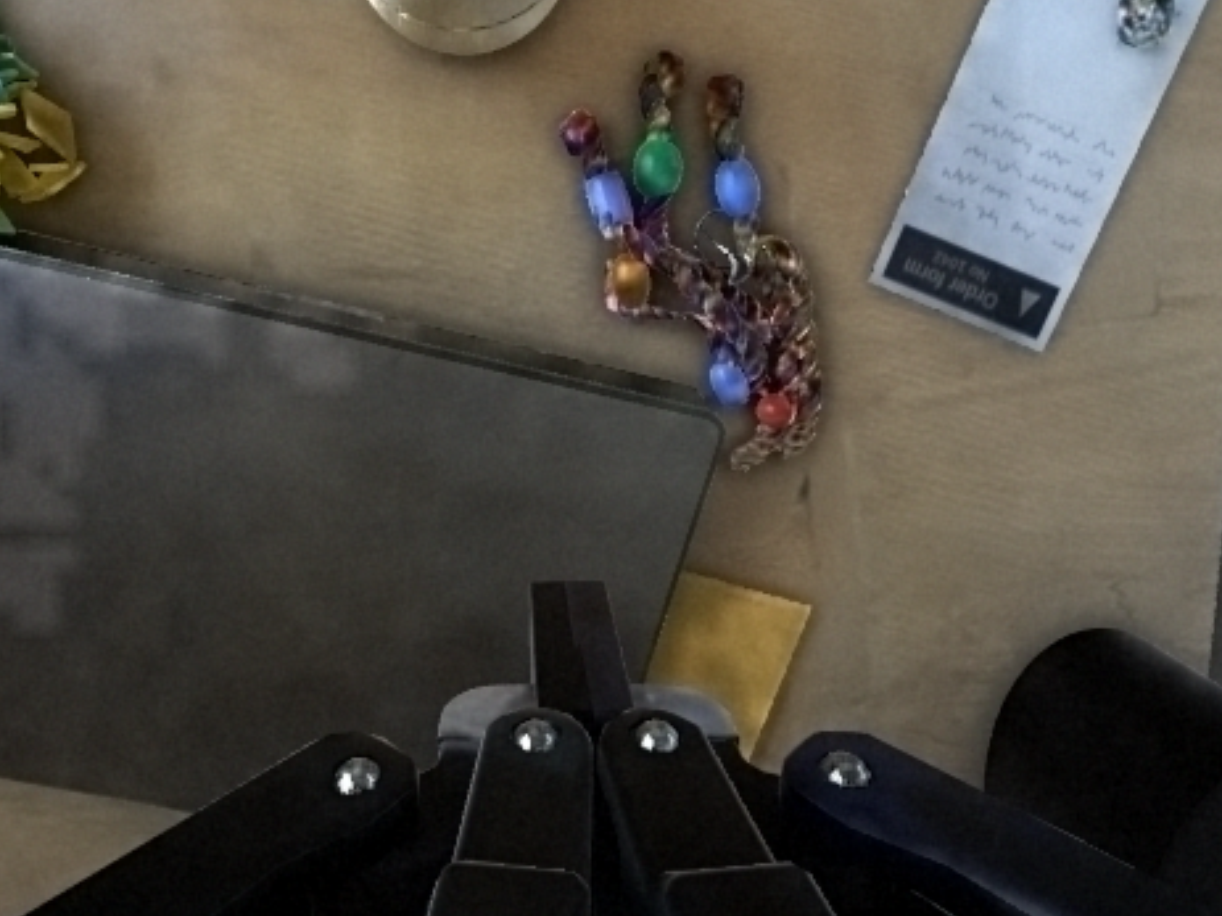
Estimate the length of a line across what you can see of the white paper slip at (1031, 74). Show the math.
Real size ≈ 9.1 cm
Edges: (968, 47), (1147, 124)
Size in the image = sqrt((1147 - 968)^2 + (124 - 47)^2) = 195 px
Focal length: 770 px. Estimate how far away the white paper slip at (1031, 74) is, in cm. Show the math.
Depth = focal length * real size / size in the image = 770 * 9.1 / 195 = 35.9 cm
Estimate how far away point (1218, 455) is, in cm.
37.2
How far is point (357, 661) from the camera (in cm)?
33.8
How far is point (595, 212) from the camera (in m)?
0.33
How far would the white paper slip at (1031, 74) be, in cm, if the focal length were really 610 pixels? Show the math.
Depth = focal length * real size / size in the image = 610 * 9.1 / 195 = 28.5 cm
